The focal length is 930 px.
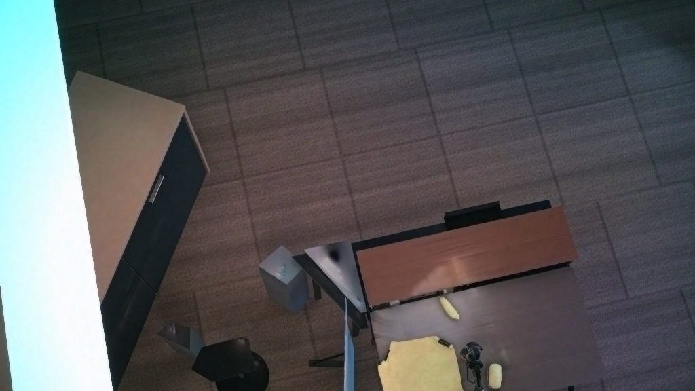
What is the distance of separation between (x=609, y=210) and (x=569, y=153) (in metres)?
0.345

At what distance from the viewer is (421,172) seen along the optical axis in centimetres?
456.8

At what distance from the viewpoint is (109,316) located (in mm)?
3730

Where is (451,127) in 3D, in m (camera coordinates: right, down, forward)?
(0.523, -0.339, 4.640)

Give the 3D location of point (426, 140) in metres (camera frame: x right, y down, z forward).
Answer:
(0.395, -0.276, 4.619)

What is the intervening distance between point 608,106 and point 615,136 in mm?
163

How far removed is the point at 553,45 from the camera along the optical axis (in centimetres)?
478.3

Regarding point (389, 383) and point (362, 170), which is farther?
point (362, 170)

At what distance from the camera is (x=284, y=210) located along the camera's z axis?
14.772ft

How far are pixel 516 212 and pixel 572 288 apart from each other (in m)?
0.379

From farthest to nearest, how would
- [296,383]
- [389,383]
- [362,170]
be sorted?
1. [362,170]
2. [296,383]
3. [389,383]

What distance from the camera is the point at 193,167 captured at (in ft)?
13.933

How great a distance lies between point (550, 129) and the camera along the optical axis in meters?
4.642

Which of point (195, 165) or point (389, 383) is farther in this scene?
point (195, 165)

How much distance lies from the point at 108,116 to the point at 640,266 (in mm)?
2554

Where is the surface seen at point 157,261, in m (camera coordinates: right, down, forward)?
(-0.855, 0.297, 4.156)

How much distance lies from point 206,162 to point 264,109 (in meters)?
0.440

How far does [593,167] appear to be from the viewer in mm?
4584

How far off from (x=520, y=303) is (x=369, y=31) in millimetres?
1822

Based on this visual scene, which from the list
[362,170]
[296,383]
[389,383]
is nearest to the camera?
[389,383]

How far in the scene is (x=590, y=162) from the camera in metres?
4.591

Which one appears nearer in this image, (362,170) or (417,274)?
(417,274)

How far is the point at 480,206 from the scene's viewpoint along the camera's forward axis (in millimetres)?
3719
